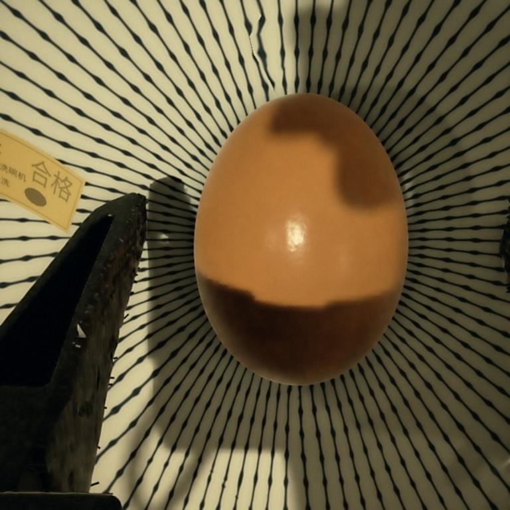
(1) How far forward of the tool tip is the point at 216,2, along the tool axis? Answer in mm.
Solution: 34 millimeters
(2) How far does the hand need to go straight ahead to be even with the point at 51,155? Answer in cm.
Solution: 2.0 centimeters
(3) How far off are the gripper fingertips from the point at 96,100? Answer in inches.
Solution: 2.3 inches
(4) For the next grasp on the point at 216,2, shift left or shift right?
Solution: left
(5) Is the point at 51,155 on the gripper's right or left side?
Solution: left
